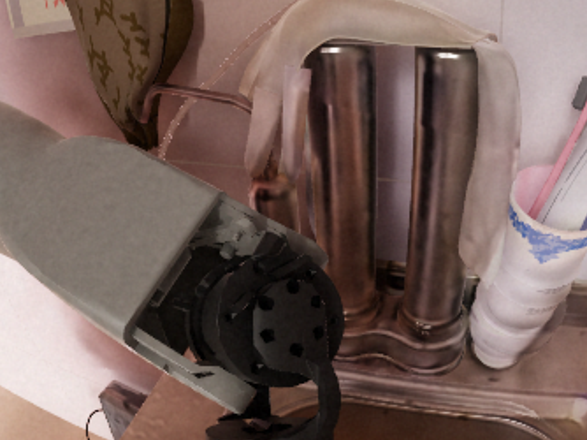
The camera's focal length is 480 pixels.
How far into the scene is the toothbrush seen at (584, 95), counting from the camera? 32.1cm
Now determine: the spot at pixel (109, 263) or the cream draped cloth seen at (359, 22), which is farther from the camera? The cream draped cloth seen at (359, 22)
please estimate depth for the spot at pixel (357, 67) 31.9cm
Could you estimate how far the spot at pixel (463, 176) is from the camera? 33.3cm
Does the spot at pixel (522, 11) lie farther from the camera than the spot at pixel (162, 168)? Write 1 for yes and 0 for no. 1
